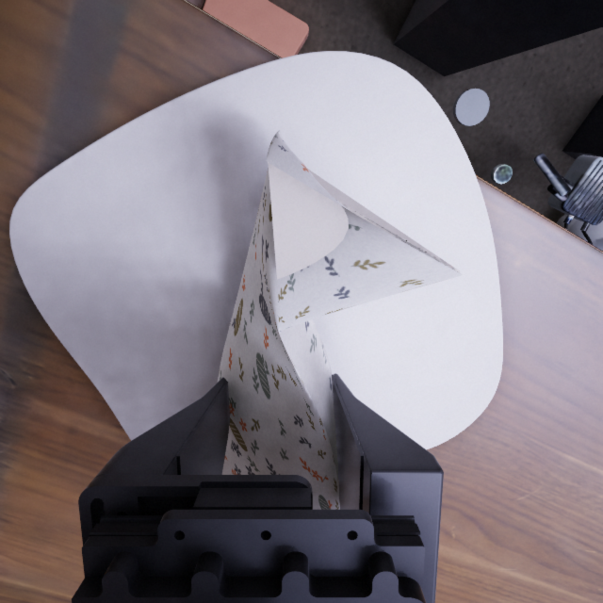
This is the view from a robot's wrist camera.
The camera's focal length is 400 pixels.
In the depth comparison of the spot at pixel (131, 600) and the spot at pixel (17, 130), the closer one is the spot at pixel (131, 600).
The white patterned pen bag @ (270, 429) appears at a camera distance of 159 mm.
The distance from the camera to the spot at pixel (329, 211) comes out to 106 mm.
Between the spot at pixel (405, 148) and the spot at pixel (425, 321), the one that comes first in depth is the spot at pixel (405, 148).
The estimated depth of the spot at pixel (250, 284) from the camera is 152 mm.
The camera sees the spot at pixel (21, 154) at a depth of 172 mm.
A straight line from the white patterned pen bag @ (270, 429) to the spot at pixel (250, 284) would be 59 mm long.
